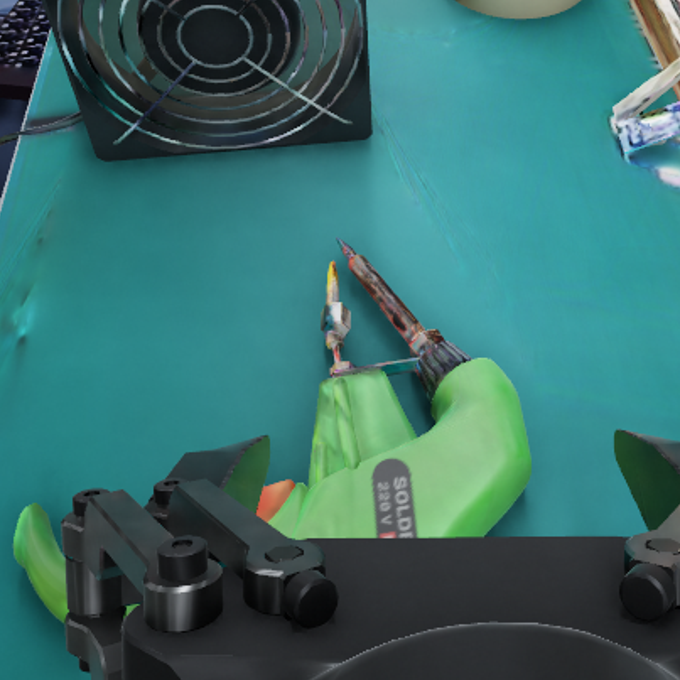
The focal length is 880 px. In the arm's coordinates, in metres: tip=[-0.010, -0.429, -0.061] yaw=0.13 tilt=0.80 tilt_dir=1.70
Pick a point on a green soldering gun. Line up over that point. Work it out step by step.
Green soldering gun: pixel (476, 436)
Going straight down, the gripper lands at: (438, 494)
Offset right in the picture ≈ 0.012 m
Offset up in the picture ≈ 0.018 m
Picture right, in the arm's axes = (cos(yaw), sin(yaw)) = (cos(0.13), sin(0.13)) = (0.992, 0.130)
Picture up, in the arm's axes = (-sin(yaw), cos(yaw)) = (-0.130, 0.992)
Move = offset right × picture right + offset up × picture up = 0.012 × (0.992, 0.130) + 0.018 × (-0.130, 0.992) = (0.010, 0.019) m
New position = tip + move = (-0.010, -0.429) + (0.010, 0.019) = (0.000, -0.410) m
Length of the move = √(0.010² + 0.019²) = 0.021 m
Lined up before moving (within 0.02 m)? 0.021 ≥ 0.02, so no
